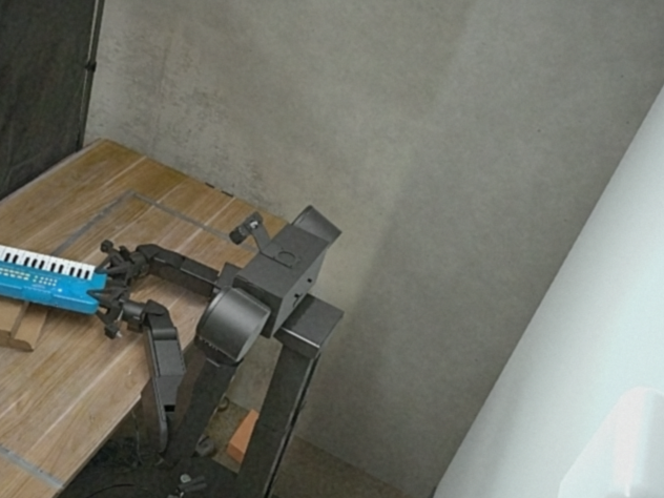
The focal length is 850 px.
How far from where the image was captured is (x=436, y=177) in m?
2.535

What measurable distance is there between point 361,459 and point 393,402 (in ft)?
1.051

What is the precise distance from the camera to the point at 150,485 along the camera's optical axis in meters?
2.853

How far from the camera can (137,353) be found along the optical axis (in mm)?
2120

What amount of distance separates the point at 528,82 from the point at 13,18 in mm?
1386

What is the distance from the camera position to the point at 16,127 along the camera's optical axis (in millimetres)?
2453

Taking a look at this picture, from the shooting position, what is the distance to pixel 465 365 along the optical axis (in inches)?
110.23

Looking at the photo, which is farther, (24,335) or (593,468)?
(24,335)

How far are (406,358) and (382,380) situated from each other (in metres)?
0.138

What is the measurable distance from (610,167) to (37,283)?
1532mm

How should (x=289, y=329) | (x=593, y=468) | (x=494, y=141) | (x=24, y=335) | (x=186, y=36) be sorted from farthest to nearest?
(x=186, y=36)
(x=494, y=141)
(x=24, y=335)
(x=289, y=329)
(x=593, y=468)

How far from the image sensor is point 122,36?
2702 mm

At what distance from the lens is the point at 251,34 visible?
2.539 m

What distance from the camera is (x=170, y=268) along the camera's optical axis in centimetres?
224.1

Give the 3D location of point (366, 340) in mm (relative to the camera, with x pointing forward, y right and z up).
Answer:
(2902, 116, -314)

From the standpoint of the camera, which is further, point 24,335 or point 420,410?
point 420,410

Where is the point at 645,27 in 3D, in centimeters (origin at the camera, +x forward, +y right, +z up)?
(215.4, 77.1, 54.4)
